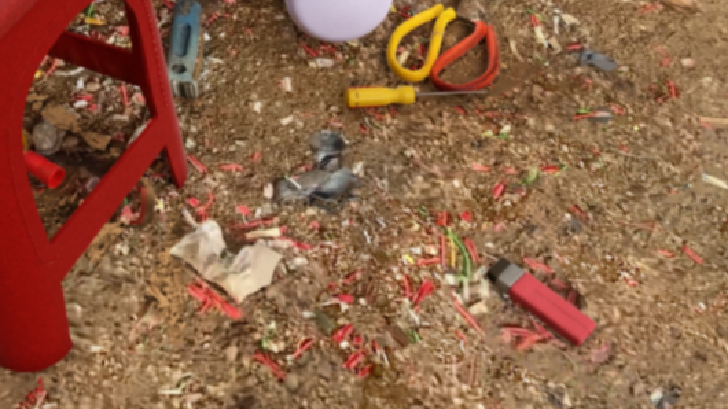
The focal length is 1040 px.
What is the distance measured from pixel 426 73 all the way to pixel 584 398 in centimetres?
31.8

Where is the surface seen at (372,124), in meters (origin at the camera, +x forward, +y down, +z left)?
(0.857, -0.066, -0.007)

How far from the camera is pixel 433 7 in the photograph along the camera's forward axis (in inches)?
37.22

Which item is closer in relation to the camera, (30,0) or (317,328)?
(30,0)

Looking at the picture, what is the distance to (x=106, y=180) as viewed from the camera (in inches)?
26.47

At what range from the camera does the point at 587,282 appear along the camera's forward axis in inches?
30.72

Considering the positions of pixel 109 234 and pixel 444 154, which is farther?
pixel 444 154

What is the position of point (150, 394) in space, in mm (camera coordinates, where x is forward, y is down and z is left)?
(675, 124, 139)

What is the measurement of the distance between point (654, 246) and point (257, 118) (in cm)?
33.1

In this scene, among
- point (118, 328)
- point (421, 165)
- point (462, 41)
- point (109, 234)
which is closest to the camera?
point (118, 328)

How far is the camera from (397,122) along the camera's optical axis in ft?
2.826

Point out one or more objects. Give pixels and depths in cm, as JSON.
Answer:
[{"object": "knife", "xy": [187, 21], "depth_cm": 87.7}, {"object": "small red plastic cap", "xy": [32, 161], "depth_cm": 76.6}, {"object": "off-white crumpled scrap", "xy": [236, 269], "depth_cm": 74.1}, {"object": "scissors", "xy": [477, 4], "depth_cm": 96.0}, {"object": "red lighter", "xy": [541, 299], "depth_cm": 75.1}]

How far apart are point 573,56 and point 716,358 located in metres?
0.316

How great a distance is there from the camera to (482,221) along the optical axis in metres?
0.805

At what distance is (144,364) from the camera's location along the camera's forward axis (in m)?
0.689

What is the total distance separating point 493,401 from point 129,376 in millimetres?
244

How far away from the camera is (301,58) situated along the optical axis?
89.6cm

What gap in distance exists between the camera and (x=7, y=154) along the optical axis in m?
0.558
